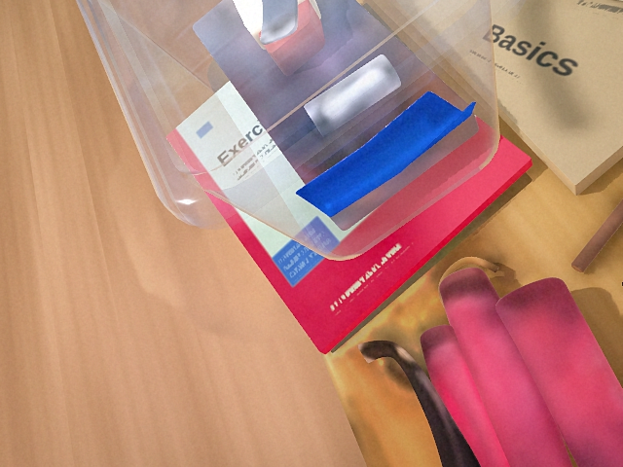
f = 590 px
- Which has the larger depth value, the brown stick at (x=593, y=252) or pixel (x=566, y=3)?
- pixel (x=566, y=3)
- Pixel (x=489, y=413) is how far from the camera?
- 31.9 cm
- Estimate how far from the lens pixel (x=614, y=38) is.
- 39.3 cm
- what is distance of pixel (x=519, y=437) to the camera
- 30.4 cm
